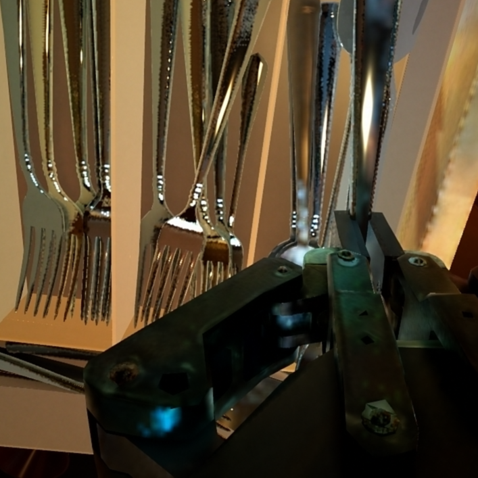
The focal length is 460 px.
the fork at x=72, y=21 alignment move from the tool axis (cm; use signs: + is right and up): -13, 7
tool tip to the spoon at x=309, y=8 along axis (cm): 9
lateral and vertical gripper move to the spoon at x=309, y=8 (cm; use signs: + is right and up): -1, 8
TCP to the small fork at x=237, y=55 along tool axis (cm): 9
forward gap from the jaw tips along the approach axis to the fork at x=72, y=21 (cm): 9
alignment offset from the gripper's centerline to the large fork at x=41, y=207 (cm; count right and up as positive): -17, -3
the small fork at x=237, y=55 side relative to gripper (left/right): left
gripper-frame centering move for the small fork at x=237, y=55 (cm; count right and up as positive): -5, 6
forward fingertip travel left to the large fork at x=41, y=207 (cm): 10
